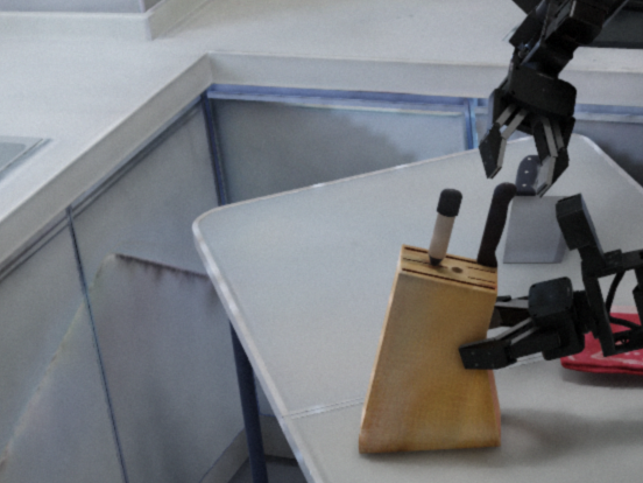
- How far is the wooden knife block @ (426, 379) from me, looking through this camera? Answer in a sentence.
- It's roughly 188cm from the lens.
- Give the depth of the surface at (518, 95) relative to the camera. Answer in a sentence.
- The depth is 194cm.
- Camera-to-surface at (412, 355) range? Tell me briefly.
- About 186cm from the camera.
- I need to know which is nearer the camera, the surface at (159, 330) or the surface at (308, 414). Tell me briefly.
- the surface at (308, 414)
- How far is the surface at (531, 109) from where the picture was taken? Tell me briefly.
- 195cm or so.
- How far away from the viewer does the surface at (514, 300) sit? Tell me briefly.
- Roughly 192cm from the viewpoint.
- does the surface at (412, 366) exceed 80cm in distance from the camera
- yep
